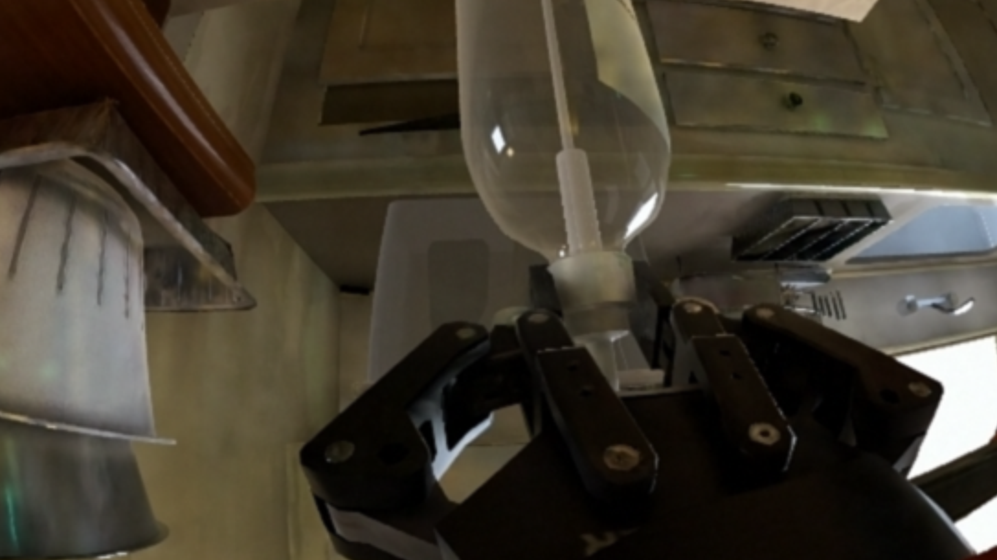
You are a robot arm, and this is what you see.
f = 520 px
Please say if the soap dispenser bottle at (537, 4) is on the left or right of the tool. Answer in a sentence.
Measured against the claw, the soap dispenser bottle at (537, 4) lies left.
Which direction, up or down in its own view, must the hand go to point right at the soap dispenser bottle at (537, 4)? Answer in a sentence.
Judging by the wrist camera, the tool tip reaches alignment with the soap dispenser bottle at (537, 4) by moving up.
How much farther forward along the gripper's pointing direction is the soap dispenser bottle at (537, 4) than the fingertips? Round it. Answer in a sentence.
The forward distance from the fingertips along the tool axis to the soap dispenser bottle at (537, 4) is 1 cm.
